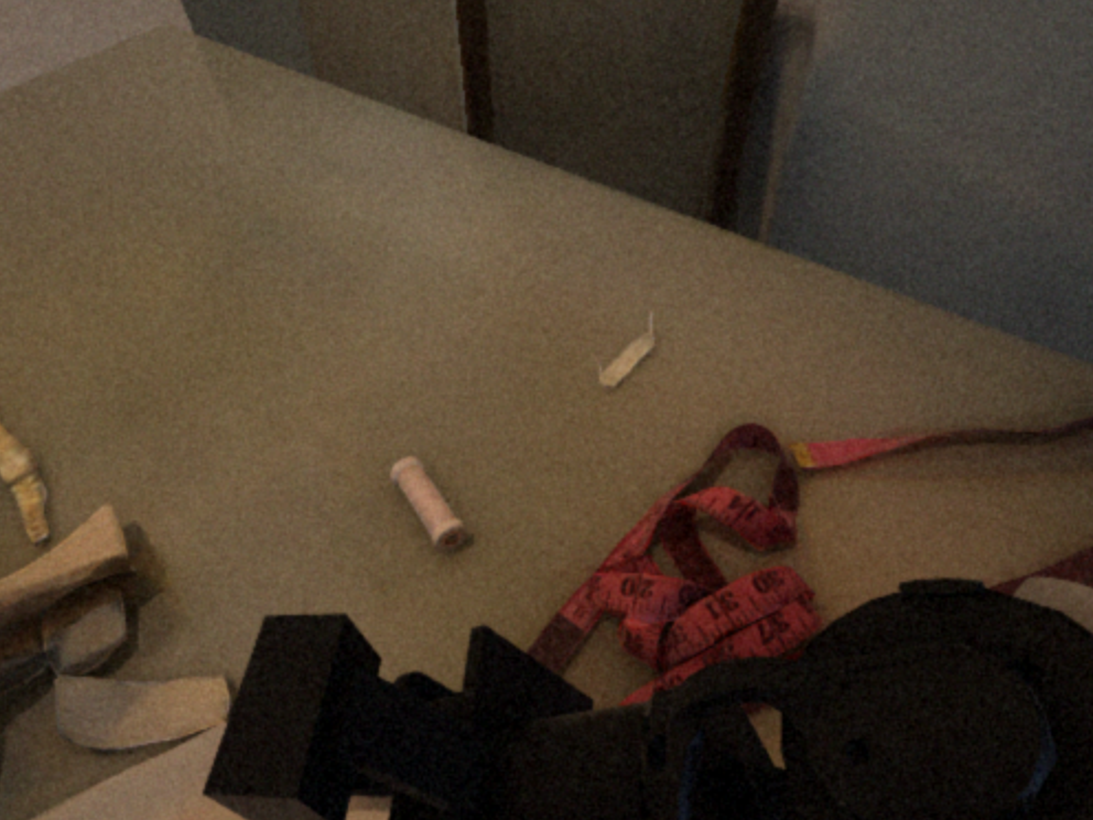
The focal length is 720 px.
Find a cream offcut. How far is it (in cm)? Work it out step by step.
Location: (131, 704)
Endpoints: (142, 681), (142, 744)
Apparent span = 744 − 681 = 63 px
True span ≈ 2.8 cm
Distance from the camera = focal length × true span / apparent span = 720 × 2.8 / 63 = 32.0 cm
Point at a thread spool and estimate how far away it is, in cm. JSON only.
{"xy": [430, 508], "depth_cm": 37.5}
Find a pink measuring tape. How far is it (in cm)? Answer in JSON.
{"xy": [708, 613], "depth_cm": 29.9}
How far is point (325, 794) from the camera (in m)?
0.156
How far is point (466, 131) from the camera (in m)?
0.893
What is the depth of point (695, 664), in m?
0.293
